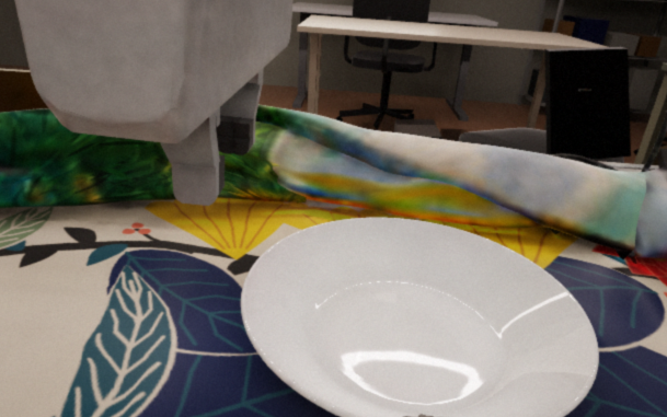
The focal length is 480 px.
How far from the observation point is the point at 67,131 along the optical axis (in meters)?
0.440

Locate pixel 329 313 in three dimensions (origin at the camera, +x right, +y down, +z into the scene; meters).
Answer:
(-0.003, 0.069, 0.318)

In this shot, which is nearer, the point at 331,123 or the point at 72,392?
the point at 72,392

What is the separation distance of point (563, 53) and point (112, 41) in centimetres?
153.5

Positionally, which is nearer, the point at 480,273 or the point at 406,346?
the point at 406,346

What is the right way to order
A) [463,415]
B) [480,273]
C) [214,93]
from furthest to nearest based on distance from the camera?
[480,273], [463,415], [214,93]

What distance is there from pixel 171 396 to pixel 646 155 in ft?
6.061

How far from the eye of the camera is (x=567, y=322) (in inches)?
11.21

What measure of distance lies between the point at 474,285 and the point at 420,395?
0.359 ft

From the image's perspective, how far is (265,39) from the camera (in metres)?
0.218

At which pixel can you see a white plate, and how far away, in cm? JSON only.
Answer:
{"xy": [357, 302], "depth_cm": 33.0}

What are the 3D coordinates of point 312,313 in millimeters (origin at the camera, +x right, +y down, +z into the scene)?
(-14, 68, 315)

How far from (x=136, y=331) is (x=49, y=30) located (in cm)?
22.6

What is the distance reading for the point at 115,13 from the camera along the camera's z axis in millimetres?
111

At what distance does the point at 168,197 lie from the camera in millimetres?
459

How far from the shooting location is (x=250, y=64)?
0.191 m

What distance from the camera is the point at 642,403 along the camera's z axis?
273 millimetres

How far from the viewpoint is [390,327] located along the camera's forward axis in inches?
12.10
